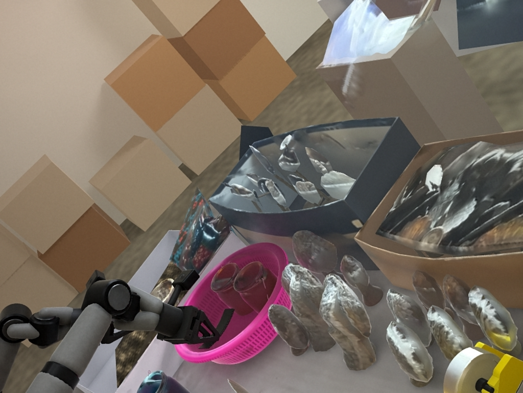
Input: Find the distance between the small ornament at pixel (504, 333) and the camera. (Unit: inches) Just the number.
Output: 32.5
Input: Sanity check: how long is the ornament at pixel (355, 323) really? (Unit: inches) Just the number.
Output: 6.7
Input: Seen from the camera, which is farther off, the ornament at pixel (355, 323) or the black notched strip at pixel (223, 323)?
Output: black notched strip
